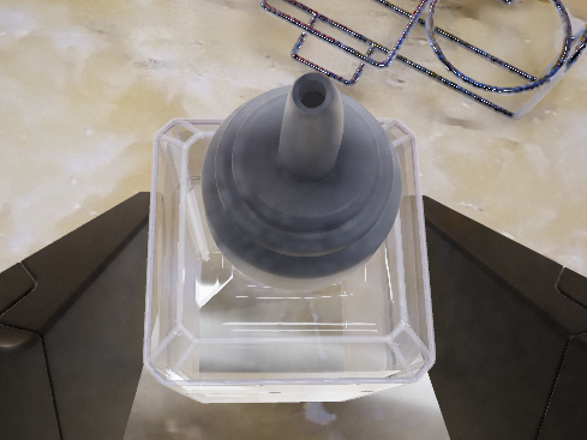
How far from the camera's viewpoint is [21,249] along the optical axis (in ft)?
0.77

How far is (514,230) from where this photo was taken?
247 mm

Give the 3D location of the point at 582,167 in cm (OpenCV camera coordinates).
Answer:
(11.6, -2.1, 25.4)

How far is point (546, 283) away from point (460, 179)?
182 mm

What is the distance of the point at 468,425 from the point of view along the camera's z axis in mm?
84

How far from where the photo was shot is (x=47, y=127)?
0.25 m

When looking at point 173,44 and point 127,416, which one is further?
point 173,44

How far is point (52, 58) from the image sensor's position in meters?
0.25

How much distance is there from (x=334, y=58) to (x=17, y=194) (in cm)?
13.8

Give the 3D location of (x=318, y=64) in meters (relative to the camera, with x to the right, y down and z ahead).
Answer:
(0.010, -0.065, 0.259)

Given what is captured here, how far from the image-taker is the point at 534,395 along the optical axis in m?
0.07

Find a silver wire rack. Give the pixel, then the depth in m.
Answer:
[552,79], 0.221 m

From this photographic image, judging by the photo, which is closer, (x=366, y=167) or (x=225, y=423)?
(x=366, y=167)

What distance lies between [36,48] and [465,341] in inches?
9.05

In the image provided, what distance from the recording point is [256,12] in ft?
0.86

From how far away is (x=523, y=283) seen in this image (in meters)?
0.07

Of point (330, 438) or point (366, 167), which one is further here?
point (330, 438)

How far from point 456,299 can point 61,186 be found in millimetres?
193
